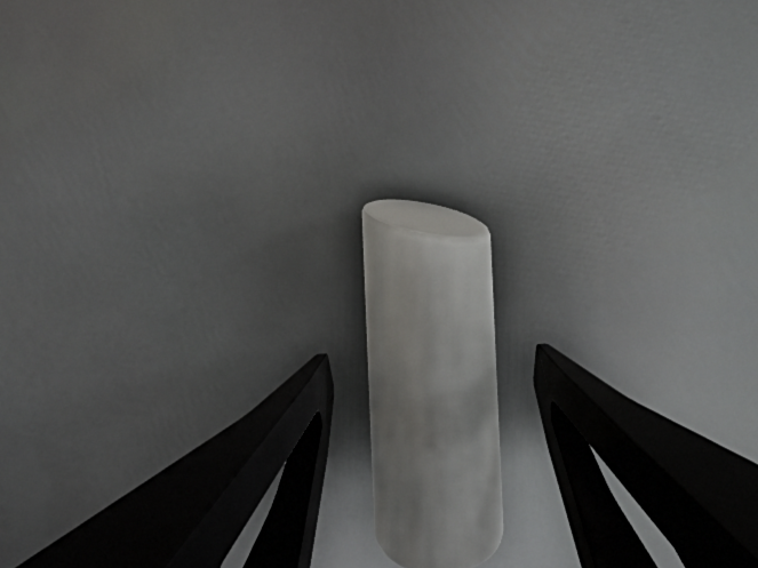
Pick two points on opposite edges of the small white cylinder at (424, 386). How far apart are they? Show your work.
Physical size ≈ 3.2 cm
Endpoints: (369, 389), (497, 384)
Apparent size = √((497 − 369)² + (389 − 384)²) = 128 px
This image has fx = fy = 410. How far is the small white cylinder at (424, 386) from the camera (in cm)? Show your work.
Depth = focal length × physical size ÷ apparent size = 410 × 3.2 ÷ 128 = 10.2 cm
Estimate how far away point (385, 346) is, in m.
0.099
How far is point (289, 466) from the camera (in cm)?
9.5
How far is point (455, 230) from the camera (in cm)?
10.2
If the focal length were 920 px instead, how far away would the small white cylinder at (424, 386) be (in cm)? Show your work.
Depth = focal length × physical size ÷ apparent size = 920 × 3.2 ÷ 128 = 23.0 cm
